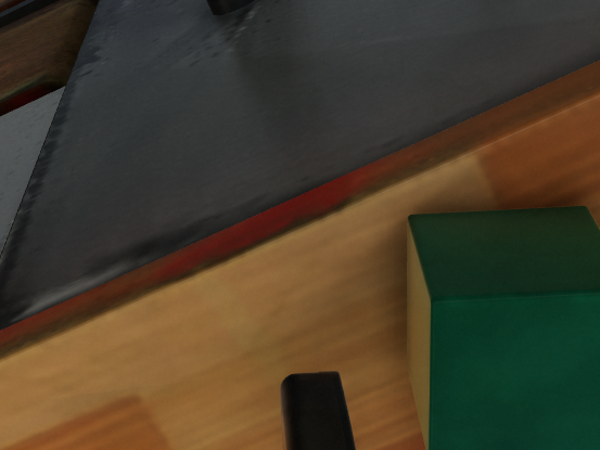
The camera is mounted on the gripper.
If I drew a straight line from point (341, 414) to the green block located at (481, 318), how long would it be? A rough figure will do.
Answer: Approx. 2 inches.
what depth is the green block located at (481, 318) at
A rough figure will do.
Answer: Approx. 7 inches.
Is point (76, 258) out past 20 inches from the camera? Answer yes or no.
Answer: No.
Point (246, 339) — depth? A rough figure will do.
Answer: Approx. 9 inches.
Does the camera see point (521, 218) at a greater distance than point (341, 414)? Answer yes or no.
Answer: Yes.
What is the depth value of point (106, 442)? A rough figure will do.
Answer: Approx. 9 inches.
